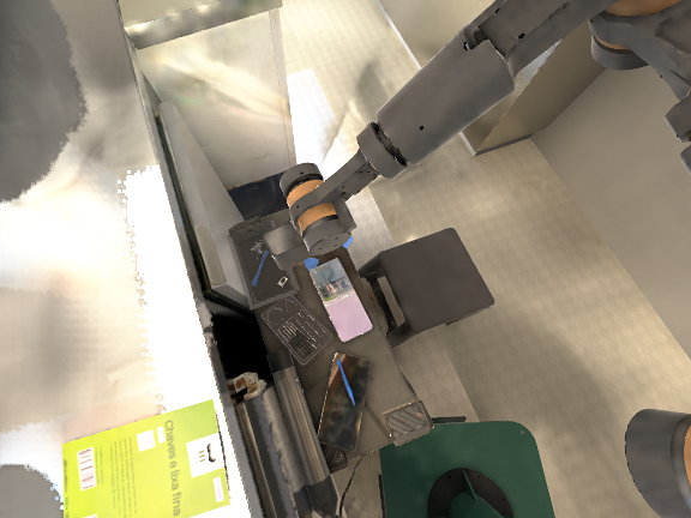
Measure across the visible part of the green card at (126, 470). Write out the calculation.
Physical span ≈ 19.4 cm
Edges: (63, 481), (222, 454)
Span in the image = sqrt((222 - 63)^2 + (481 - 454)^2) = 161 px
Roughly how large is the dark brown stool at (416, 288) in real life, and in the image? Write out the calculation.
Physical span ≈ 38.3 cm
Edges: (379, 305), (473, 263)
Span in the image = sqrt((473 - 379)^2 + (305 - 263)^2) = 103 px
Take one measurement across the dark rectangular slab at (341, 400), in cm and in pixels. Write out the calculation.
Physical span ≈ 7.6 cm
Edges: (325, 397), (364, 405)
Span in the image = sqrt((364 - 325)^2 + (405 - 397)^2) = 40 px
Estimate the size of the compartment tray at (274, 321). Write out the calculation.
Physical span ≈ 13.7 cm
Edges: (272, 305), (319, 352)
Span in the image = sqrt((319 - 272)^2 + (352 - 305)^2) = 66 px
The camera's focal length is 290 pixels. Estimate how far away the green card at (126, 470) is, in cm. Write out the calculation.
Depth = focal length * physical span / span in the image = 290 * 19.4 / 161 = 34.9 cm
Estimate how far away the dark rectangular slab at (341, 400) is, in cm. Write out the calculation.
Depth = focal length * physical span / span in the image = 290 * 7.6 / 40 = 55.1 cm
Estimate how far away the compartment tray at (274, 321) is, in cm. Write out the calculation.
Depth = focal length * physical span / span in the image = 290 * 13.7 / 66 = 60.2 cm
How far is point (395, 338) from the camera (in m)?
1.026
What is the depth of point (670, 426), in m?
0.227
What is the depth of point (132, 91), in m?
0.508
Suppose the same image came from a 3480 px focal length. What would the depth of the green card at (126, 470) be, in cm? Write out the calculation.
Depth = focal length * physical span / span in the image = 3480 * 19.4 / 161 = 419.3 cm
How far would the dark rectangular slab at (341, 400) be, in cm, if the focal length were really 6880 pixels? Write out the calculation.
Depth = focal length * physical span / span in the image = 6880 * 7.6 / 40 = 1307.2 cm
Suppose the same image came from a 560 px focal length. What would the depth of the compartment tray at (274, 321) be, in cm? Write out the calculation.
Depth = focal length * physical span / span in the image = 560 * 13.7 / 66 = 116.2 cm
